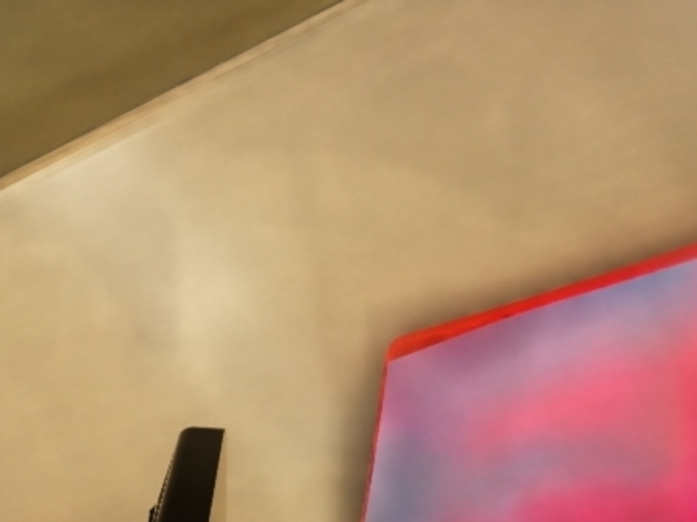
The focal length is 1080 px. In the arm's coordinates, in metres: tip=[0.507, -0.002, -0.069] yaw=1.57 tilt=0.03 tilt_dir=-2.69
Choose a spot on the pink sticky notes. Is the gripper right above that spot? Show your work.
Pink sticky notes: pixel (607, 428)
Spot straight below the gripper: (489, 424)
Error right in the image ≈ 0.020 m
Error up in the image ≈ 0.001 m
Image right, in the arm's axes = (cos(yaw), sin(yaw)) = (cos(1.57), sin(1.57)) = (0.001, 1.000)
Image up, in the arm's axes = (-sin(yaw), cos(yaw)) = (-1.000, 0.001)
Move = error right × image right + error up × image up = 0.020 × (0.001, 1.000) + 0.001 × (-1.000, 0.001) = (-0.001, 0.020) m
New position = tip + move = (0.507, -0.002) + (-0.001, 0.020) = (0.506, 0.018) m
Length of the move = √((-0.001)² + 0.020²) = 0.02002 m
Lined up (within 0.02 m)? 0.02002 ≥ 0.02, so no
